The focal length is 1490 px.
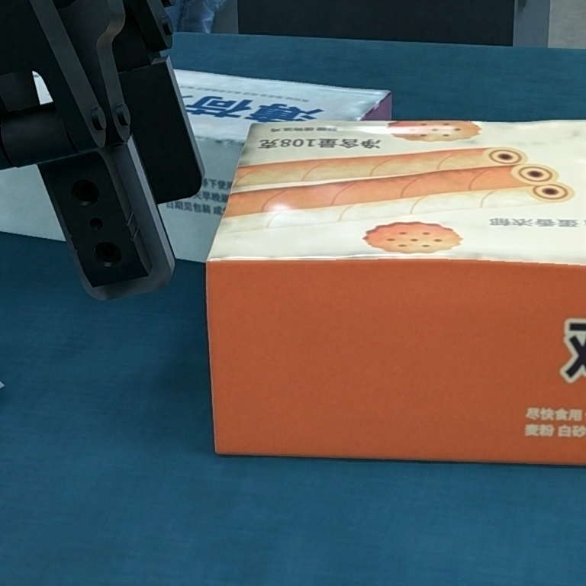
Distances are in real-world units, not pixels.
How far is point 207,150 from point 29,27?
141mm

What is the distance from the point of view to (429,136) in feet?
1.29

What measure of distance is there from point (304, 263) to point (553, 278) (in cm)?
5.4

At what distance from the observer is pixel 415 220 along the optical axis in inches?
13.56

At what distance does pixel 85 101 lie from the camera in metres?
0.31

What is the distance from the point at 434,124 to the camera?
0.40 meters

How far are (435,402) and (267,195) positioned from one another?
0.07 meters

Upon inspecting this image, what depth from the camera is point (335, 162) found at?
378 mm

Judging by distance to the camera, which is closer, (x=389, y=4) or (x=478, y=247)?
(x=478, y=247)

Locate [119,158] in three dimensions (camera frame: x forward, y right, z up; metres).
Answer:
(0.338, -0.039, 0.031)

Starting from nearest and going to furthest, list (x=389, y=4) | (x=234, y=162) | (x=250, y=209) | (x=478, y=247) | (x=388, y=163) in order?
(x=478, y=247) → (x=250, y=209) → (x=388, y=163) → (x=234, y=162) → (x=389, y=4)

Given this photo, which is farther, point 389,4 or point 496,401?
point 389,4

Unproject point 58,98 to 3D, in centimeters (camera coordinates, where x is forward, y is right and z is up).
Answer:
(30.3, -4.8, 3.9)

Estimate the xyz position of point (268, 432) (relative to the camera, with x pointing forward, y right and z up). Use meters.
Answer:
(0.348, -0.006, -0.032)

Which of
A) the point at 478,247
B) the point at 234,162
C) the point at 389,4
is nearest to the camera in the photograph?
the point at 478,247

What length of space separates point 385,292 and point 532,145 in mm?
80

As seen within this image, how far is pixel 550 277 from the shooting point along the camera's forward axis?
1.062 feet

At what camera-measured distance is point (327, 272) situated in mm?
328

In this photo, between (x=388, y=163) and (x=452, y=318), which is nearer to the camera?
(x=452, y=318)

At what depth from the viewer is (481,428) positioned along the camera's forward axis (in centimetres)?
34.2

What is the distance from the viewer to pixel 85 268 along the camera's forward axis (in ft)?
1.13

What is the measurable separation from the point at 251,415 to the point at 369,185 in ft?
0.21
